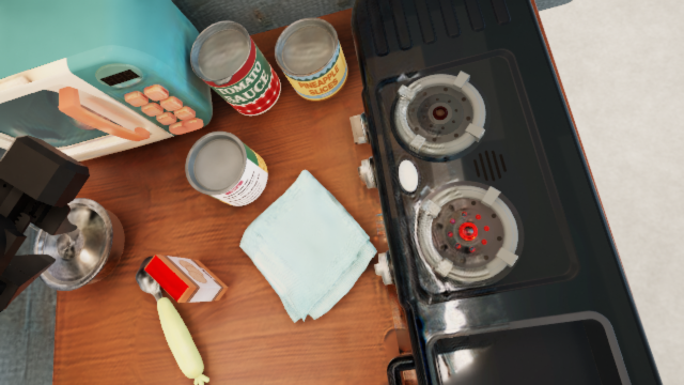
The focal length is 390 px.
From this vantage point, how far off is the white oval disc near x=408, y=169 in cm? ~35.5 centimetres
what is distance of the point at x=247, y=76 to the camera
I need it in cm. ~38.8 centimetres
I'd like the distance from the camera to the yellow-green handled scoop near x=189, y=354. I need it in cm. ~38.4 centimetres
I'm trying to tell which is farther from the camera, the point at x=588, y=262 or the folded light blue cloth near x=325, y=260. The folded light blue cloth near x=325, y=260
